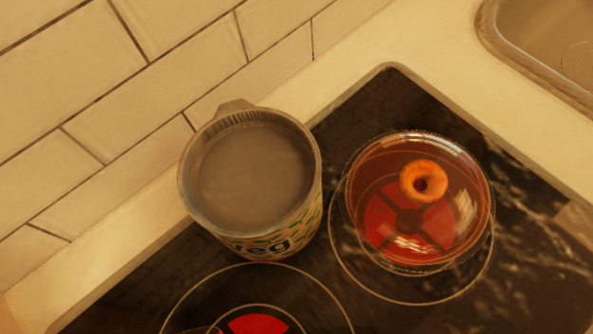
depth reading for the clear pot lid located at (403, 204): 18.3 centimeters
viewer distance to the surface at (329, 219): 20.0 centimeters
the surface at (17, 155) range from camera: 15.6 centimeters
the surface at (161, 139) depth estimate: 20.8 centimeters
the surface at (58, 91) observed depth: 15.1 centimeters
farther item, the surface at (19, 255) vs the surface at (309, 184): the surface at (19, 255)
the surface at (181, 184) depth (from camera): 15.8 centimeters
